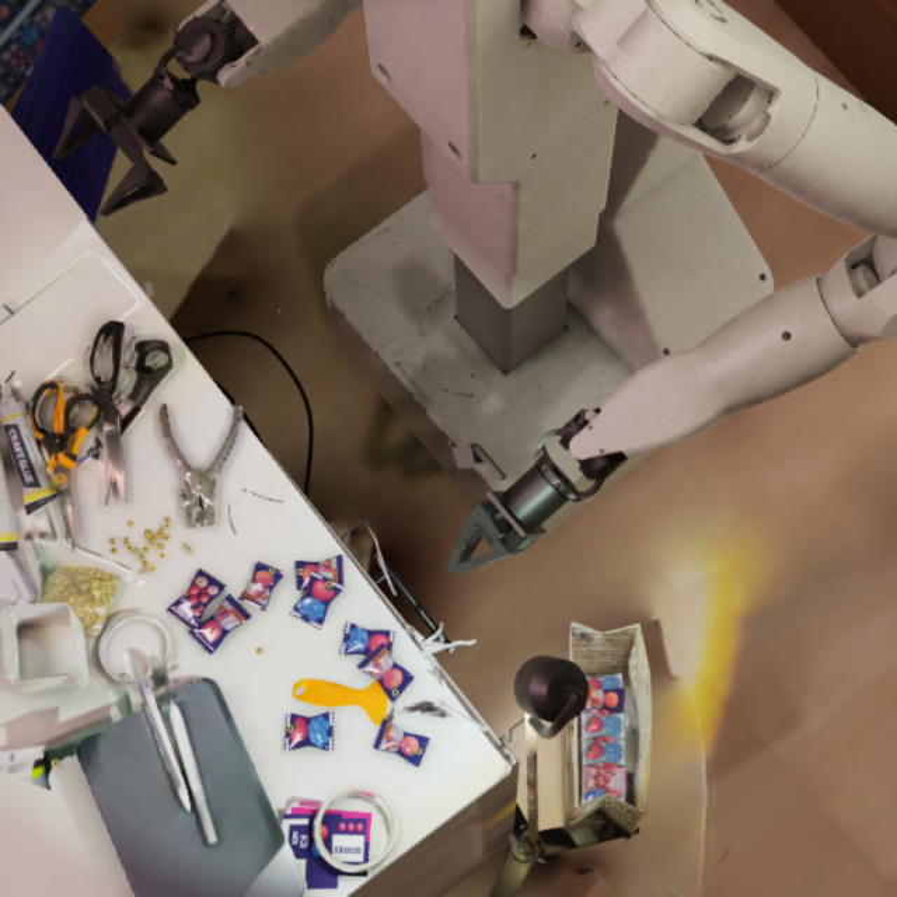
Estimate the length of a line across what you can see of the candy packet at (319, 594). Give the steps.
Actual size: about 5.8 cm
Edge pixels: (305, 622), (329, 577)
Apparent size = sqrt((329 - 305)^2 + (622 - 577)^2) = 51 px
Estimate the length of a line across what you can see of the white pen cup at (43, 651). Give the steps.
Actual size: about 10.3 cm
Edge pixels: (40, 604), (47, 692)
Apparent size = sqrt((47 - 40)^2 + (692 - 604)^2) = 88 px
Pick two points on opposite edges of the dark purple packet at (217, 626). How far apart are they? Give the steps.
Actual size: about 6.6 cm
Edge pixels: (199, 644), (241, 604)
Apparent size = sqrt((241 - 199)^2 + (644 - 604)^2) = 58 px
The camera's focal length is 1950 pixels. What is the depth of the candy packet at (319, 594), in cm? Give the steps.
Distance = focal length * actual size / apparent size = 1950 * 5.8 / 51 = 221.8 cm
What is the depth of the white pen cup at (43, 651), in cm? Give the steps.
Distance = focal length * actual size / apparent size = 1950 * 10.3 / 88 = 228.2 cm
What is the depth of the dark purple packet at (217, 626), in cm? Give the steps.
Distance = focal length * actual size / apparent size = 1950 * 6.6 / 58 = 221.9 cm
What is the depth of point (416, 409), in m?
2.893
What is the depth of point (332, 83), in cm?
329.9
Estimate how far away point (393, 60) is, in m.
2.054
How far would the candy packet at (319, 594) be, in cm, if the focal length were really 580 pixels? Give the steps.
Distance = focal length * actual size / apparent size = 580 * 5.8 / 51 = 66.0 cm
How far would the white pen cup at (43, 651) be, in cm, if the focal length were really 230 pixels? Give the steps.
Distance = focal length * actual size / apparent size = 230 * 10.3 / 88 = 26.9 cm
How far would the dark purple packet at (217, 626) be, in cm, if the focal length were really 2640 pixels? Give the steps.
Distance = focal length * actual size / apparent size = 2640 * 6.6 / 58 = 300.4 cm
